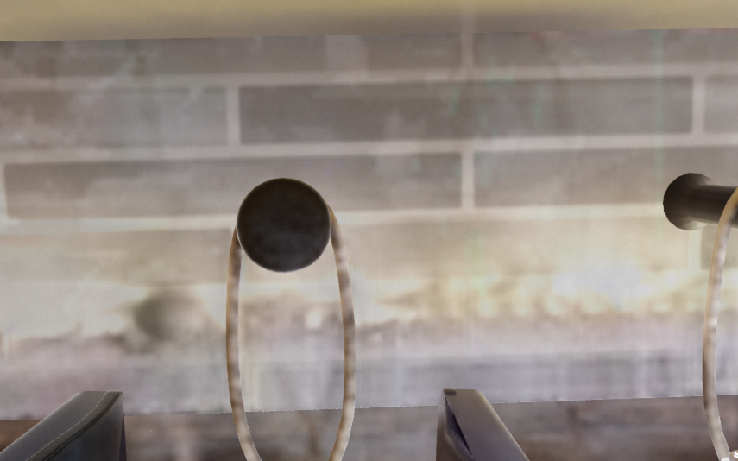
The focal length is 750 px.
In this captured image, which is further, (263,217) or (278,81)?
(278,81)

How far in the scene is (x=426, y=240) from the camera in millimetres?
182

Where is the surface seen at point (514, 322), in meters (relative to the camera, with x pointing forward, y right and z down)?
(0.184, 0.036, 0.023)

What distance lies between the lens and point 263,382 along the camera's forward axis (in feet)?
0.598

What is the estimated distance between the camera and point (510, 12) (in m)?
0.155

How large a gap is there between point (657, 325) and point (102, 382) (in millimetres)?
137

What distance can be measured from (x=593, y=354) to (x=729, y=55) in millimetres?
79

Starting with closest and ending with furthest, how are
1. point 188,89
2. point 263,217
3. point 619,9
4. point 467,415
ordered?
point 467,415, point 263,217, point 619,9, point 188,89

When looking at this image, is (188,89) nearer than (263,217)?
No

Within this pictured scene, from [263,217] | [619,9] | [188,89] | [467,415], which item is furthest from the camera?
[188,89]

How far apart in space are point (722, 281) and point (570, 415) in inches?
2.21

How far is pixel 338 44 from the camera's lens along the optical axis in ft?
0.580

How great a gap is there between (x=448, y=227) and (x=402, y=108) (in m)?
0.031

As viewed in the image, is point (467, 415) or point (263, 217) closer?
point (467, 415)

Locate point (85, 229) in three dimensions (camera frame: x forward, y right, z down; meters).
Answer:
(0.177, -0.067, 0.000)

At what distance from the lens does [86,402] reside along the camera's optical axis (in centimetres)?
10.4

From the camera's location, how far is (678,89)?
0.182 metres

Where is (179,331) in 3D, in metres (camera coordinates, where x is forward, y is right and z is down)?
(0.180, -0.046, 0.025)

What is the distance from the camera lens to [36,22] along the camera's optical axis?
0.494ft

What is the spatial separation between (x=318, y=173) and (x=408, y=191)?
0.072 feet

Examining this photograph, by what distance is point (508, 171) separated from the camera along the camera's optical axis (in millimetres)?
181

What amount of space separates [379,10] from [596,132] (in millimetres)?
65

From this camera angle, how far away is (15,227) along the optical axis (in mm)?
176
